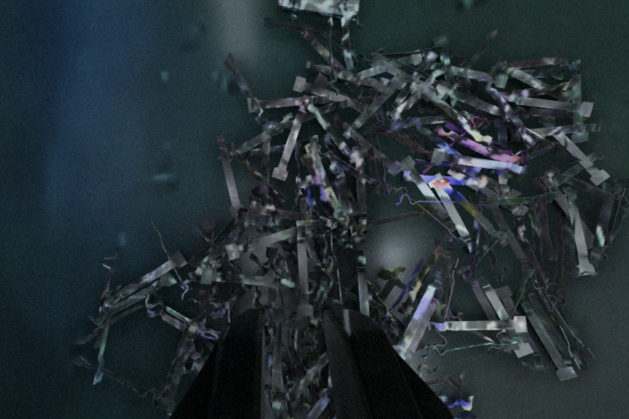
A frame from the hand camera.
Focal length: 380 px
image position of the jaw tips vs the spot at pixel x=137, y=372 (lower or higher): higher
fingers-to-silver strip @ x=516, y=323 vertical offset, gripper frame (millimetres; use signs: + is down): 17
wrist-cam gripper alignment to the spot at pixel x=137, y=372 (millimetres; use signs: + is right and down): (-54, 34)
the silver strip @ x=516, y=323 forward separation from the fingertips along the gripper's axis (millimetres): 17
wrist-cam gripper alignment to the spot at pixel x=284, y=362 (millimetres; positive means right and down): (-3, 30)
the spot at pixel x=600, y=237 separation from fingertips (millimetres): 118
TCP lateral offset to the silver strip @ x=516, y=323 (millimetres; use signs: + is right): 77
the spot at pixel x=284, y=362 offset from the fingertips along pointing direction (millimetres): 16
